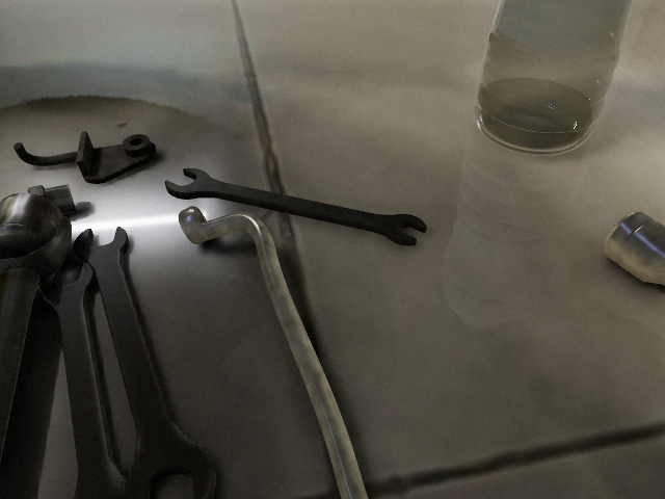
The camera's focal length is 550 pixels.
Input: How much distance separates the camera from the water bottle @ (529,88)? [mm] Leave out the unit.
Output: 250
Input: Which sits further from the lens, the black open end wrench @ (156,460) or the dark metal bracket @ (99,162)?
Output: dark metal bracket
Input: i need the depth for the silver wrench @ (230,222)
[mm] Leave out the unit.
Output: 214
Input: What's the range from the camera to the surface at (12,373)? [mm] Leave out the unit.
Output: 164
